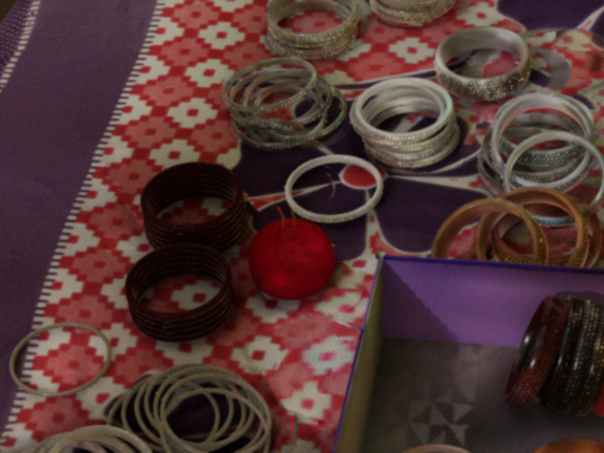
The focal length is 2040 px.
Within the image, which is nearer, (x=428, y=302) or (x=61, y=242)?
(x=428, y=302)

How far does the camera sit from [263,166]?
4.462ft

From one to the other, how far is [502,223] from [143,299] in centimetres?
23.0

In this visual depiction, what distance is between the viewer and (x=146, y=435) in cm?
118.7

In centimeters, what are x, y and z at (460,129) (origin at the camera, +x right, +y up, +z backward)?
(10.7, 6.5, -137.0)

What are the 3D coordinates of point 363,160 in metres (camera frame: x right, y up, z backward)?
(0.040, 0.043, -1.343)

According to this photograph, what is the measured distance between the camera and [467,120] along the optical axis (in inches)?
54.20

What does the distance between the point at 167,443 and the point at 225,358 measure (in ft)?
0.28

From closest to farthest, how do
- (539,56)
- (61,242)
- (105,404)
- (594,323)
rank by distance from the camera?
(594,323)
(105,404)
(61,242)
(539,56)

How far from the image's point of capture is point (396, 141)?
133.2cm

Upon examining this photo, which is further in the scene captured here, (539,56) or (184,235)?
(539,56)

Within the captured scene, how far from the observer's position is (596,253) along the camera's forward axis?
1252 millimetres

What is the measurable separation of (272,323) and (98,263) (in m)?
0.13

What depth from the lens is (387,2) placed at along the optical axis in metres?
1.46

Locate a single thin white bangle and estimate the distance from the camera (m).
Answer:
(362, 212), 1.308 m

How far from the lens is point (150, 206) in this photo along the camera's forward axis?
4.310 feet

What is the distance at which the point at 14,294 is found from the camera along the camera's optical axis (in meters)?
1.29

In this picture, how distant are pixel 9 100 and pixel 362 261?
1.018 ft
